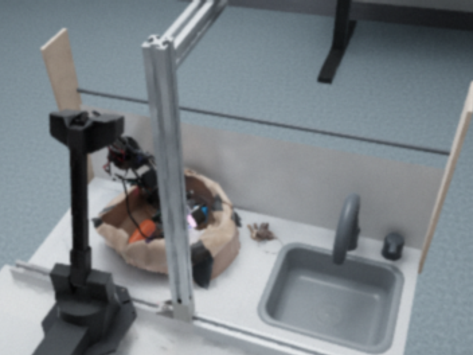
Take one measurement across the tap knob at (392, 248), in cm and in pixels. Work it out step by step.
True size ≈ 5.2 cm
Opposite edges: (389, 259), (397, 232)
Apparent size = √((397 − 389)² + (259 − 232)²) = 28 px
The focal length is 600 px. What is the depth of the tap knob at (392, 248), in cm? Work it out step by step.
Distance from the camera = focal length × true size ÷ apparent size = 600 × 5.2 ÷ 28 = 111.4 cm
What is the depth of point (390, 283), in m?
1.13
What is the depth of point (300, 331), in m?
1.04
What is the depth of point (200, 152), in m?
1.22
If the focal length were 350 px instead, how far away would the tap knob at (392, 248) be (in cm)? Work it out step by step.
Distance from the camera = focal length × true size ÷ apparent size = 350 × 5.2 ÷ 28 = 65.0 cm
